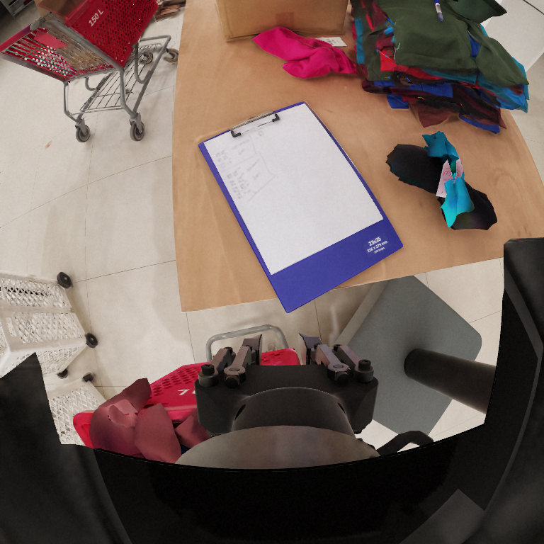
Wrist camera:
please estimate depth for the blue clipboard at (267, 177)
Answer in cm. 43.8 cm.
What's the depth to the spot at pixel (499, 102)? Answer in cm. 36.6 cm.
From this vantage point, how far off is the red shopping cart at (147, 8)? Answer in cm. 88.2 cm.
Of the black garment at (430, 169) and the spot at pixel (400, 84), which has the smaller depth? The black garment at (430, 169).
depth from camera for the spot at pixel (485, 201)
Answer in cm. 40.2 cm.
